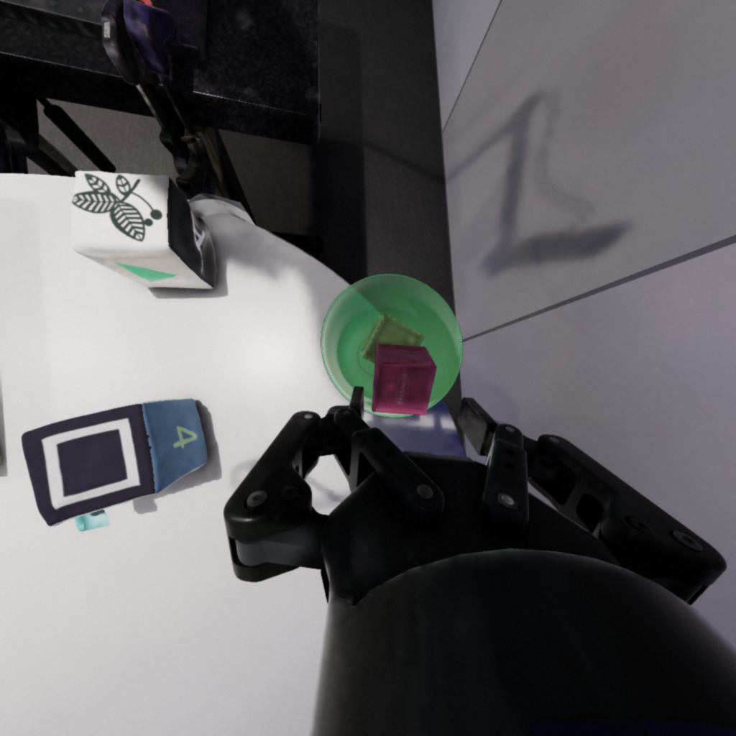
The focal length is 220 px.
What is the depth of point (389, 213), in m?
1.178
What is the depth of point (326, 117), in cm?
116.7
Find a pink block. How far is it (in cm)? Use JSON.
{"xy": [416, 376], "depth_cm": 20.2}
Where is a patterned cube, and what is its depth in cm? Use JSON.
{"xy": [123, 221], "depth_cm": 19.7}
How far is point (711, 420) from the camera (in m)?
0.396
